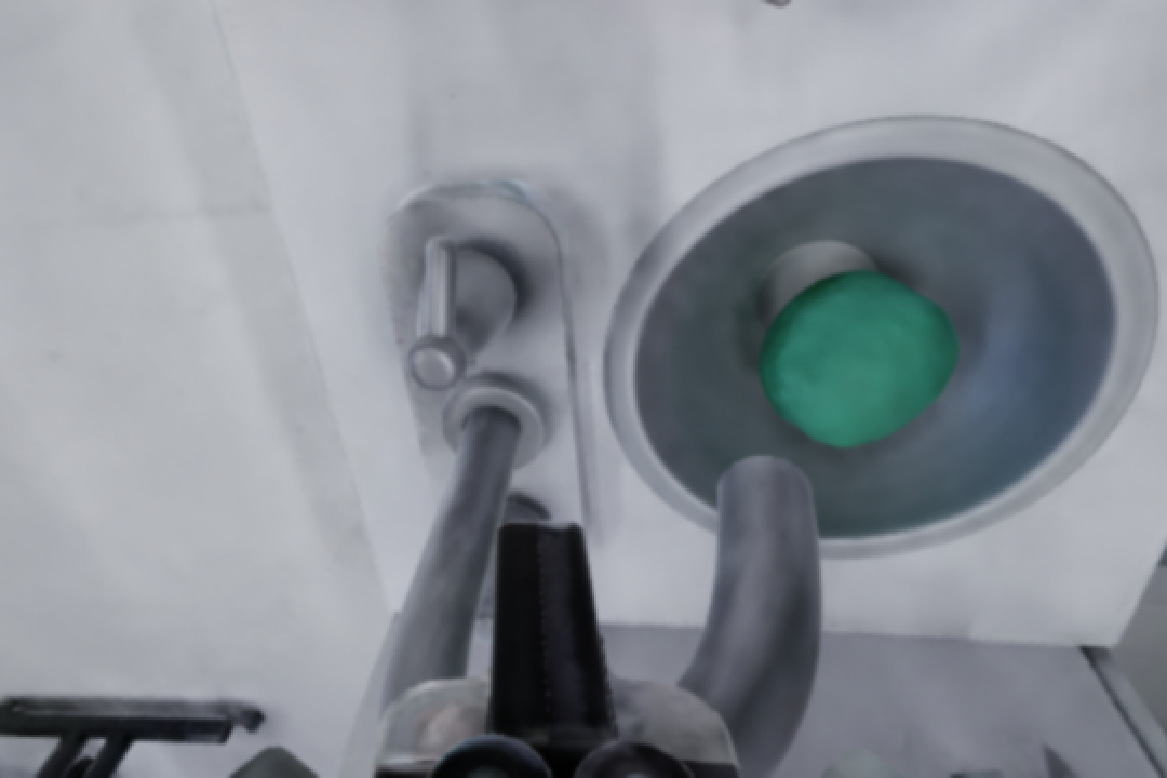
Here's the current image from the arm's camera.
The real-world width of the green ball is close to 6.1 centimetres.
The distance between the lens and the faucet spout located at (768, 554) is 12.8 centimetres.
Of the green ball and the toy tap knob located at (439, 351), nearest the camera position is the toy tap knob.
